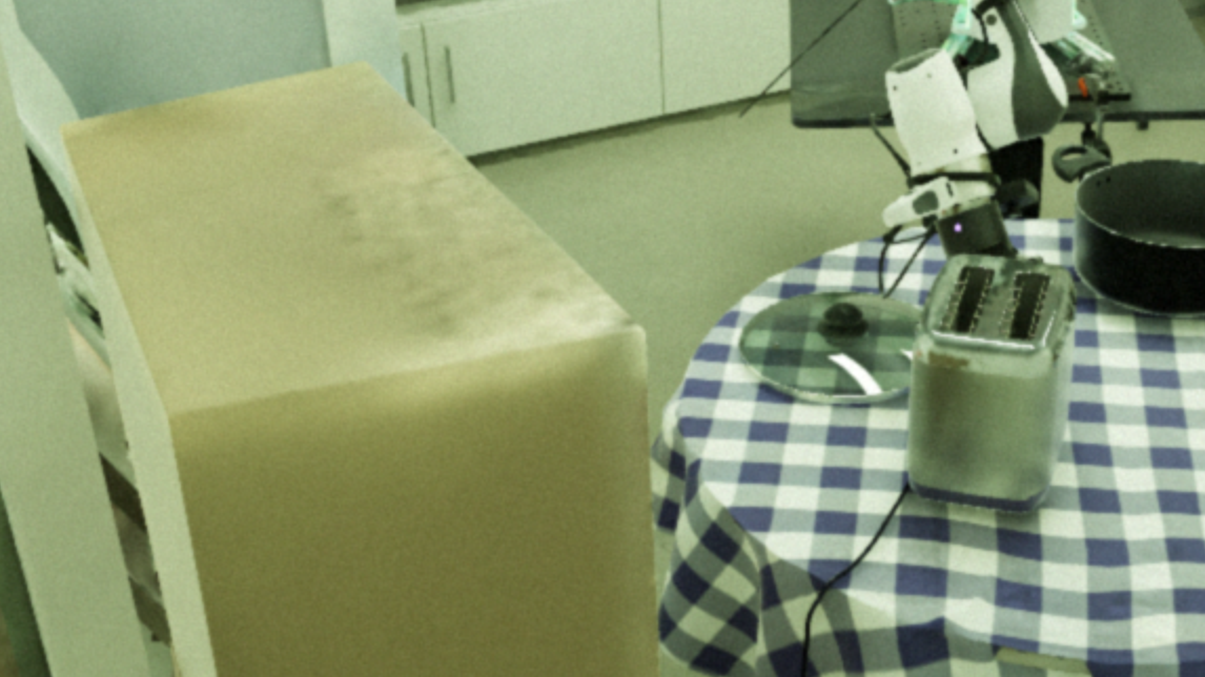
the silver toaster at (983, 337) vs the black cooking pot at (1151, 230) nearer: the silver toaster
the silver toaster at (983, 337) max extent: 0.3 m
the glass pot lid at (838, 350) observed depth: 2.0 m
